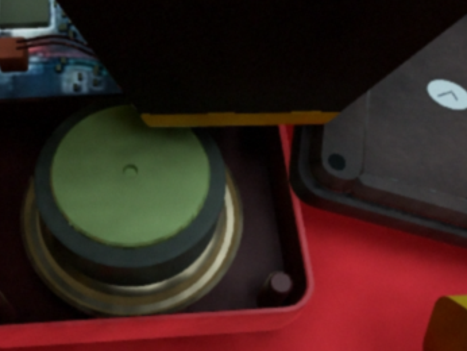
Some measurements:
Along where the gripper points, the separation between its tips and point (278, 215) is 3.8 cm.
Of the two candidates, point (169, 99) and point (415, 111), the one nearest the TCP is point (169, 99).
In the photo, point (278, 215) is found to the right of the gripper.
